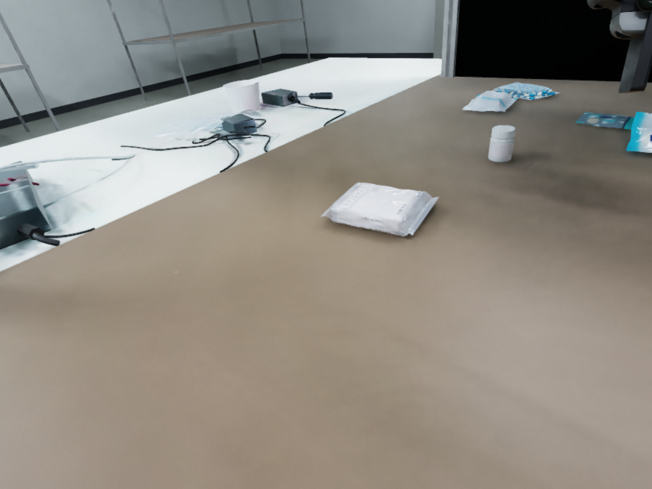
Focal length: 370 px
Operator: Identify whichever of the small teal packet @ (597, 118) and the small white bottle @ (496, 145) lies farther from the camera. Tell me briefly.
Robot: It's the small teal packet.
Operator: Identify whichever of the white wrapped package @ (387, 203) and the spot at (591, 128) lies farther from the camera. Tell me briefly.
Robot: It's the spot at (591, 128).
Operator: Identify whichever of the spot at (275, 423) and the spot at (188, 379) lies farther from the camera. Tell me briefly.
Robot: It's the spot at (188, 379).
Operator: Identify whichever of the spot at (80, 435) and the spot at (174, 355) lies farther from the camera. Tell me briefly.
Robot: It's the spot at (174, 355).
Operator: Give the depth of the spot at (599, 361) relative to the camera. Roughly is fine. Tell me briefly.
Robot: Close to 26 cm.
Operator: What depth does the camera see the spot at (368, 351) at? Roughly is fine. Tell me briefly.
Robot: About 30 cm.
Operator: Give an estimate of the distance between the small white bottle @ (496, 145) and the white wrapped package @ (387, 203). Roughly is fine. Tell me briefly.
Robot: They're about 24 cm apart.
